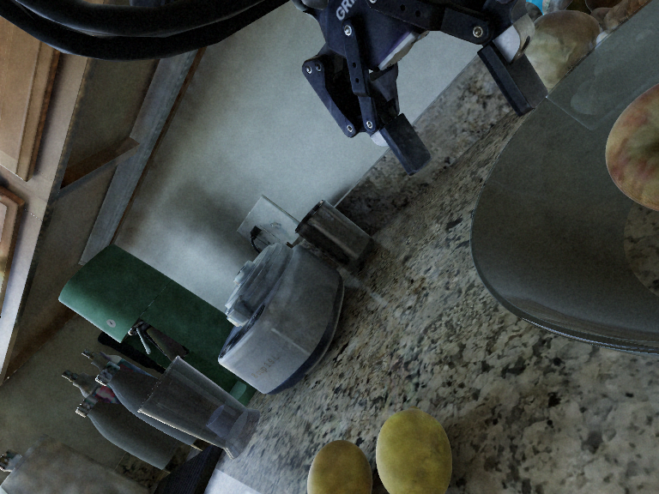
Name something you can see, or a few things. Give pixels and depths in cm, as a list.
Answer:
- translucent cup (184,397): 63.2 cm
- grey cup (330,238): 73.6 cm
- yellow lemon (416,455): 25.9 cm
- food processor (294,312): 59.1 cm

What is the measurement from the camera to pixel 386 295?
573 millimetres

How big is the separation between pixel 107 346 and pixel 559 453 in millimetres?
1256

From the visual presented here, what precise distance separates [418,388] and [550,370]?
13.7cm

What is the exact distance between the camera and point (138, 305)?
763 millimetres

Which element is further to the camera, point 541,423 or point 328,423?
point 328,423

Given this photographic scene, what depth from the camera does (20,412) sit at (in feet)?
3.251

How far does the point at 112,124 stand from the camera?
639 millimetres

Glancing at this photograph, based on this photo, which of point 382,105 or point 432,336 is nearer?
point 382,105

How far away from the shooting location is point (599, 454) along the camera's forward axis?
0.698ft

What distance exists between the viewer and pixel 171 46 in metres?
0.078

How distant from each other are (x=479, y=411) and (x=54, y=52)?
1.803 feet

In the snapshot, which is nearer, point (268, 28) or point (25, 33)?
point (25, 33)

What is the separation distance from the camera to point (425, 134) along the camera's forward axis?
679 mm

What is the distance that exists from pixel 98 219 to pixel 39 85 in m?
0.483

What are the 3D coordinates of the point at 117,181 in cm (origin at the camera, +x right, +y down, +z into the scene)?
(-43.9, -13.6, 79.3)

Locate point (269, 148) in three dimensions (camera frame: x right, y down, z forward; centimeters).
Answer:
(-12.3, -20.0, 78.2)

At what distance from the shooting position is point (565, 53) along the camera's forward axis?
0.417 metres
